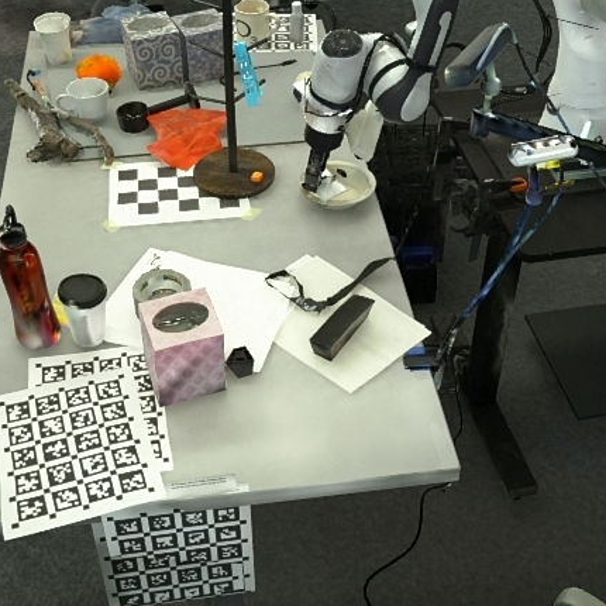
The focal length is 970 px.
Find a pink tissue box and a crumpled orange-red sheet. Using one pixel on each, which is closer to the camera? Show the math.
Pink tissue box: at (178, 374), depth: about 152.2 cm
Crumpled orange-red sheet: at (189, 131), depth: about 210.8 cm
Compare the depths: 152.2 < 210.8
Answer: pink tissue box
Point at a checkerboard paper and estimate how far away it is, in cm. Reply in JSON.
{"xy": [169, 196], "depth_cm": 198.2}
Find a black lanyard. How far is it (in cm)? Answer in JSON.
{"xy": [305, 303], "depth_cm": 174.0}
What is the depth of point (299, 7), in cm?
244.4
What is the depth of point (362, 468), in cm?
147.5
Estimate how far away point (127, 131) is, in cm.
214.8
